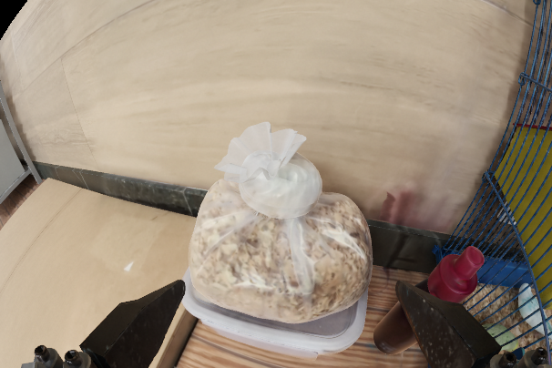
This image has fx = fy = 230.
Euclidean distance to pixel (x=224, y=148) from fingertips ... 306 mm.
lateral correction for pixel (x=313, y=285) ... Right.
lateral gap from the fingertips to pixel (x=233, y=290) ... 55 mm to the left.
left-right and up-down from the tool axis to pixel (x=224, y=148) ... 110 mm to the left, 71 mm up.
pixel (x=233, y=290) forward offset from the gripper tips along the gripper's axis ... 87 mm.
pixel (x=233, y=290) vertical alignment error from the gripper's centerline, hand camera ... 67 mm down.
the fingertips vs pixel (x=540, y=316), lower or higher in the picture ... Higher.
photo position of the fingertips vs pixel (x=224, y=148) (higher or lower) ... Lower.
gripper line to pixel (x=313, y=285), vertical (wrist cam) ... 64 mm down.
